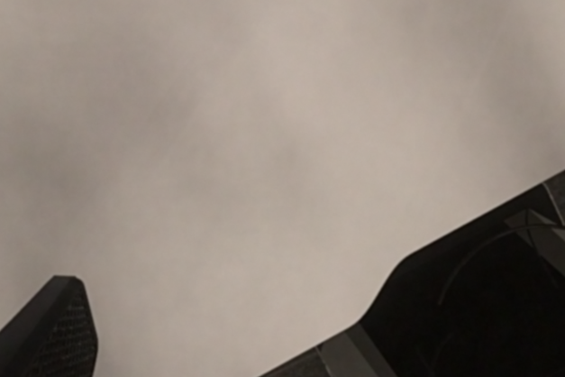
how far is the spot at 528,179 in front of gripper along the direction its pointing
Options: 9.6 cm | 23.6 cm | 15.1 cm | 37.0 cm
23.6 cm
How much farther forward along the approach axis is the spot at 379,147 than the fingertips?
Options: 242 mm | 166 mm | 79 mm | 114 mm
242 mm
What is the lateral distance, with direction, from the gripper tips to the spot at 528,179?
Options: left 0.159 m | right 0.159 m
right 0.159 m
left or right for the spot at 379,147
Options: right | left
right
